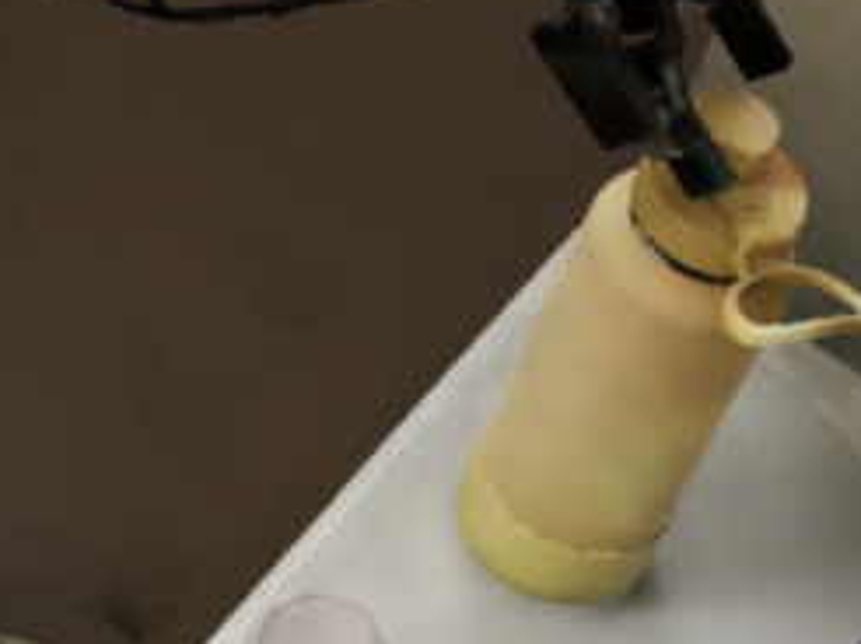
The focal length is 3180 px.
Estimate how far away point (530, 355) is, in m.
1.357
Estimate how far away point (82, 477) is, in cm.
278.8
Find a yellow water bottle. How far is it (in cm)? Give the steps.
Location: (586, 383)
Edges: (522, 352), (709, 446)
Size in the image = √((709 - 522)² + (446 - 352)²) = 209 px
Actual size ≈ 9.0 cm
Distance = focal length × actual size / size in the image = 3180 × 9.0 / 209 = 136.9 cm
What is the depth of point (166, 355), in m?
2.918
